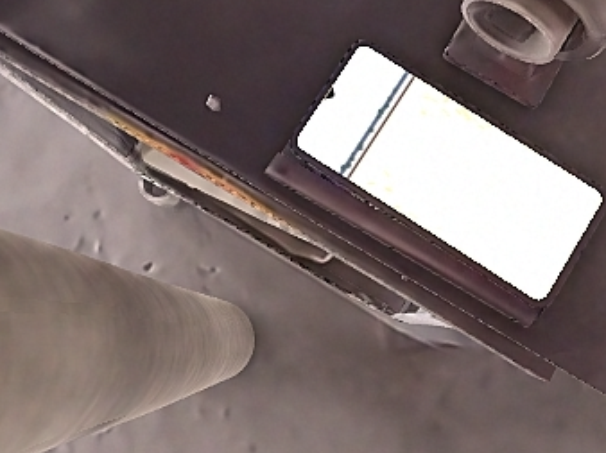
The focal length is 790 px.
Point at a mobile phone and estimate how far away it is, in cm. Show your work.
Position in the image: (386, 158)
Edges: (311, 104), (576, 263)
Apparent size = sqrt((576 - 311)**2 + (263 - 104)**2) = 309 px
Physical size ~ 16.5 cm
Depth = focal length * physical size / apparent size = 790 * 16.5 / 309 = 42.2 cm
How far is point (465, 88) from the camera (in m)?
0.442
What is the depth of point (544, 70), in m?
0.436
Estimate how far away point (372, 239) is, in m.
0.427
